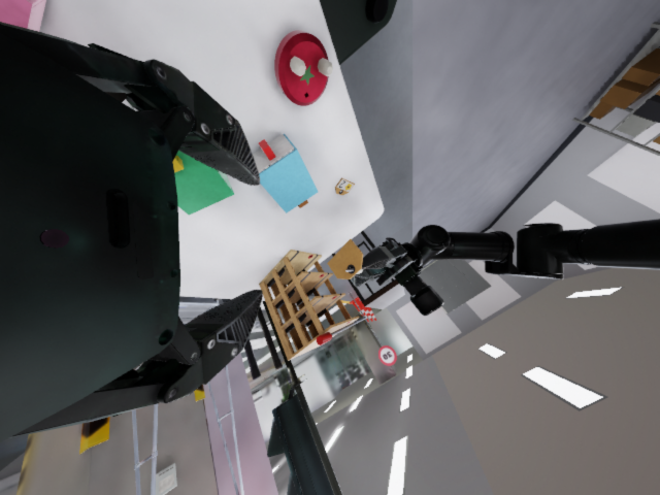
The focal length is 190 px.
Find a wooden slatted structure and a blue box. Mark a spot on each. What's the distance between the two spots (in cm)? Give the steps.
Wooden slatted structure: at (287, 297), depth ~ 56.9 cm
Blue box: at (293, 185), depth ~ 34.4 cm
Gap across the image ~ 26.9 cm
Depth gap = 56.9 - 34.4 = 22.5 cm
Distance = sqrt(gap across the image**2 + depth gap**2) = sqrt(26.9**2 + 22.5**2) = 35.1 cm
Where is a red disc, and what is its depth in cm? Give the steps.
Position in the image: (318, 81)
Edges: (274, 68), (317, 68)
Size in the image = 317 - 274 = 43 px
True size ~ 5.6 cm
Distance from the camera = focal length * true size / size in the image = 190 * 5.6 / 43 = 24.7 cm
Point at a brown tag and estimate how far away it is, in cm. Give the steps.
Position in the image: (338, 264)
Edges: (337, 251), (357, 272)
Size in the image = sqrt((357 - 337)**2 + (272 - 251)**2) = 29 px
True size ~ 4.3 cm
Distance from the camera = focal length * true size / size in the image = 190 * 4.3 / 29 = 28.2 cm
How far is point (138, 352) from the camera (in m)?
0.059
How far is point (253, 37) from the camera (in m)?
0.223
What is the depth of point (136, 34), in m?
0.184
